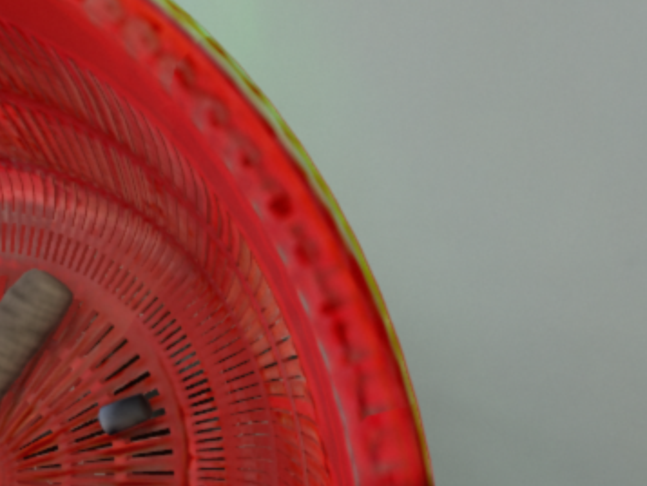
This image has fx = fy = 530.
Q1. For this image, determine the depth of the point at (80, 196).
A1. 15.7cm

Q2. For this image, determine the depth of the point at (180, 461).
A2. 14.9cm

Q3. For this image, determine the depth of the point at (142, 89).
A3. 9.2cm

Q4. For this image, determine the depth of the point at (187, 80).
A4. 8.3cm

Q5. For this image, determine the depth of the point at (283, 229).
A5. 7.8cm

